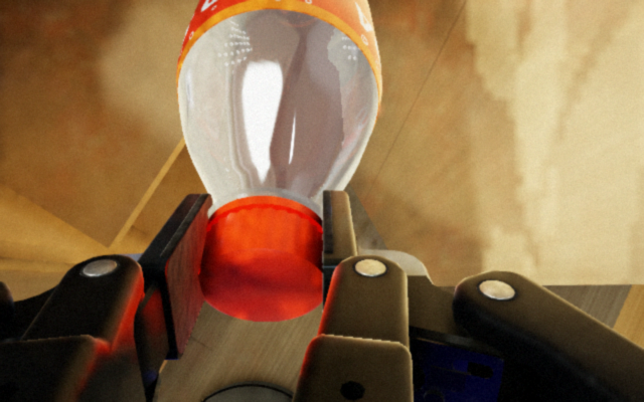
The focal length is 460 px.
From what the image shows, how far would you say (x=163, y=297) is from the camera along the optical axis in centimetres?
8.3

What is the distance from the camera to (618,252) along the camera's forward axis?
240 millimetres

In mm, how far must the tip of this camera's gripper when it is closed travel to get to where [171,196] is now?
794

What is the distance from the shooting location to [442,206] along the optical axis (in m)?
0.458

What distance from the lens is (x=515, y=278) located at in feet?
0.232

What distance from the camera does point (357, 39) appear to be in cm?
14.4

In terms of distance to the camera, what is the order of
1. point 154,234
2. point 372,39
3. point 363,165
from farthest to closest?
point 154,234 > point 363,165 > point 372,39

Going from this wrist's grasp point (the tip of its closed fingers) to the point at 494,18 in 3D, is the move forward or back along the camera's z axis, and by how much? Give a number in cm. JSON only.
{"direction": "forward", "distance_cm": 11.7}

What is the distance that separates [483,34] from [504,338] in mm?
230

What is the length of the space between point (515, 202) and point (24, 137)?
502 millimetres

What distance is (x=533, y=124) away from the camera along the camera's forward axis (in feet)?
0.823

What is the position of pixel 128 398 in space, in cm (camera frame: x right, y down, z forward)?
(-2.7, 2.7, 6.4)

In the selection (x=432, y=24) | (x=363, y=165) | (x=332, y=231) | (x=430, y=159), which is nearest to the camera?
(x=332, y=231)

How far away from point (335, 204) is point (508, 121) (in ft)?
0.672

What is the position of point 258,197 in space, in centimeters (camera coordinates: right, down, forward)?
(-1.5, -0.1, 10.6)

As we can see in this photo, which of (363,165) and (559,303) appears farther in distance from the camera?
(363,165)

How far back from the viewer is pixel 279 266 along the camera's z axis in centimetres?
9.9

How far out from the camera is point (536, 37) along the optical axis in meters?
0.215

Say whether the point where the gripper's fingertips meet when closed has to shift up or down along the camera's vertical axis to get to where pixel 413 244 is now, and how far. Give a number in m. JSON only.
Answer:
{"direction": "down", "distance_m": 0.056}

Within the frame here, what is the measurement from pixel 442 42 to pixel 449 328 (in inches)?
10.47

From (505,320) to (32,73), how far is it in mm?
597

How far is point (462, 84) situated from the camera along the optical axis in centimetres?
30.1

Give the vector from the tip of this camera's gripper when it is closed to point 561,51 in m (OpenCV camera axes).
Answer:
(0.121, -0.073, 0.085)

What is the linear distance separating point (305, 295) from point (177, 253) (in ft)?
0.107

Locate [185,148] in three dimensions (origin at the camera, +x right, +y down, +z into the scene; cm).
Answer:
(-26.3, -10.2, 88.4)

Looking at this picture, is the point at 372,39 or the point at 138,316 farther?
the point at 372,39
